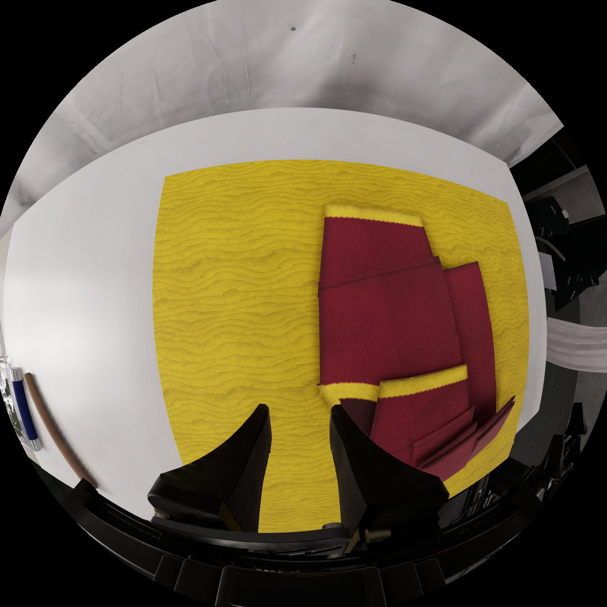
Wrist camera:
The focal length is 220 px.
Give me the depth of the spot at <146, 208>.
23.7 centimeters
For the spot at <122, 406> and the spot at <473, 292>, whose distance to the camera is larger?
the spot at <122, 406>
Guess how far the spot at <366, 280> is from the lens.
16.5 centimeters
